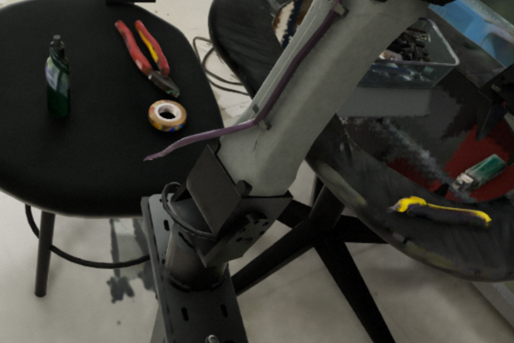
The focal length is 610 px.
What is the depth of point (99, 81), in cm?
85.4
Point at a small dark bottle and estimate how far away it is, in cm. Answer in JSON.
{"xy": [55, 73], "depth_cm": 74.3}
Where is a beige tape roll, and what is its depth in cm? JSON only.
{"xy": [154, 111], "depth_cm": 80.6}
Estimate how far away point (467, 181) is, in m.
0.747
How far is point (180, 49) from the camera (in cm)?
91.0
